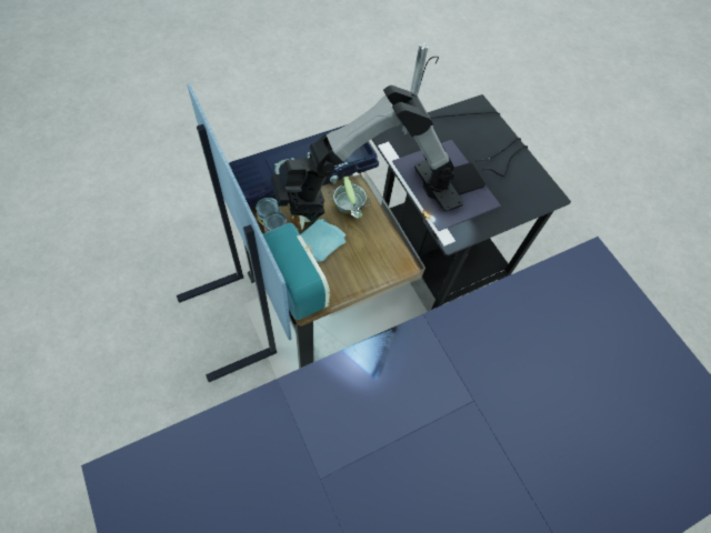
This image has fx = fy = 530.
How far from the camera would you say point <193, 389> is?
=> 201cm.
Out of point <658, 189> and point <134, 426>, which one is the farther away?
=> Point <658, 189> is deeper.
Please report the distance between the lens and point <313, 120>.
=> Looks like 272cm.
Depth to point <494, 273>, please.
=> I'd say 215cm.
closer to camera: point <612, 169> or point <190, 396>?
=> Point <190, 396> is nearer.
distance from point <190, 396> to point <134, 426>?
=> 22cm or so.
